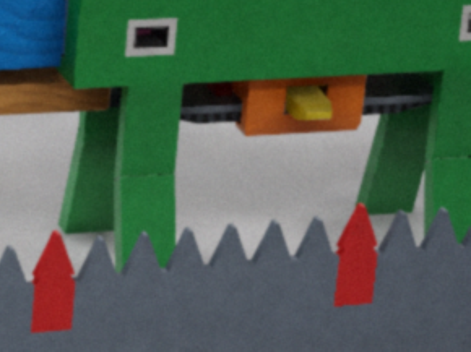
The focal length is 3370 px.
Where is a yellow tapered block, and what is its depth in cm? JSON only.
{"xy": [314, 99], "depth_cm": 106.1}
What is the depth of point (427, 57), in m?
1.066
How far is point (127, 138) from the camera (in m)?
1.045
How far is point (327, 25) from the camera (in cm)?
105.1
